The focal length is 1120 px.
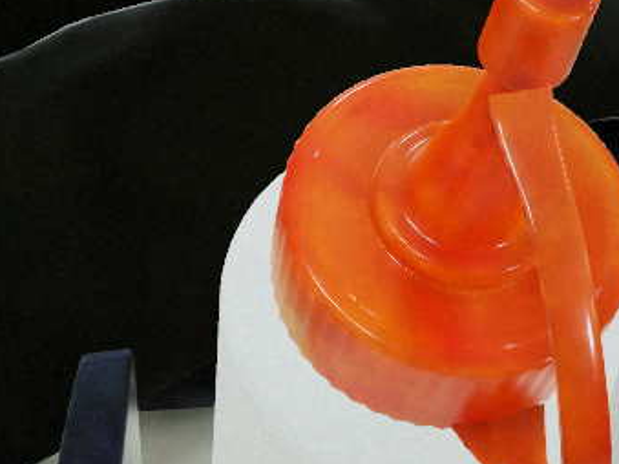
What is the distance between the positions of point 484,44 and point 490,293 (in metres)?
0.032

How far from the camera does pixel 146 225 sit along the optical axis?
0.239 meters

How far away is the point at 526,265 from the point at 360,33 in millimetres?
155

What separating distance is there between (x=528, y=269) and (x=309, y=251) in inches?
0.93

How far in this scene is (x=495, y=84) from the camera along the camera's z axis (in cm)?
10.4

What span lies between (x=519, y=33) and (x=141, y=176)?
6.31 inches

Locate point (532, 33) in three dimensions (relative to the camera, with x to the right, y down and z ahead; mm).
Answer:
(19, -16, 94)

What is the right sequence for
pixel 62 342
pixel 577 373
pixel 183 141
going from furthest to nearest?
pixel 183 141
pixel 62 342
pixel 577 373

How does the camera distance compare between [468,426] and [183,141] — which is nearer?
[468,426]

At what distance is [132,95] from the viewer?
0.841ft

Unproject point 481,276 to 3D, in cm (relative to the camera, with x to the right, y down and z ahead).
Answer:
(1.8, 0.5, 12.0)

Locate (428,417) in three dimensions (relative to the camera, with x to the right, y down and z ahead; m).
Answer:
(0.013, 0.021, 0.127)

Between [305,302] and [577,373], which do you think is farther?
[305,302]

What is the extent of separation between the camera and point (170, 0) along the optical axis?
275 mm

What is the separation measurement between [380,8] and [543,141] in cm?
18.6

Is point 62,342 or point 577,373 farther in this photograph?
point 62,342

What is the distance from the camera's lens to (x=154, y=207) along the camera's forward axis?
0.791ft

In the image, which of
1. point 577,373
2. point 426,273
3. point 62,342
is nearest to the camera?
point 577,373

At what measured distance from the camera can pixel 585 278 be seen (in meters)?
0.095

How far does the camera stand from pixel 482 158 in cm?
11.1

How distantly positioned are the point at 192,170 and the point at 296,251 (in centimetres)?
12.8

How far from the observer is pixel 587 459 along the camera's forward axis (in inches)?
3.91

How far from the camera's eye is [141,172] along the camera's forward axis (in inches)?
9.67
